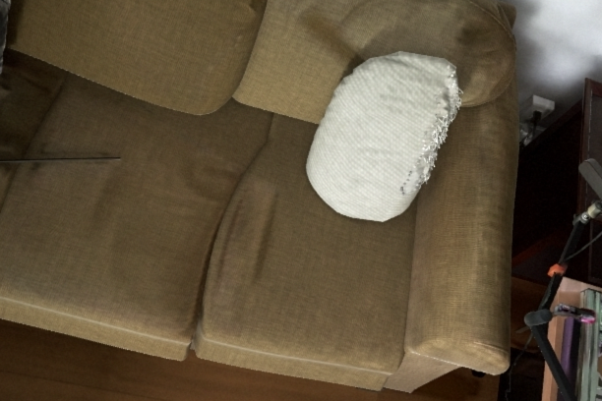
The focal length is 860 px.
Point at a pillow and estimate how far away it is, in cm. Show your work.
Pixel: (385, 172)
Edges: (326, 107), (436, 155)
Apparent span = sqrt((436 - 326)^2 + (155 - 107)^2) = 120 px
True span: about 29.3 cm
Depth = focal length * true span / apparent span = 860 * 29.3 / 120 = 210.0 cm
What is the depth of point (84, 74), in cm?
201.7
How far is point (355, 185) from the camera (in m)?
2.09
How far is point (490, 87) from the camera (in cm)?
214.3
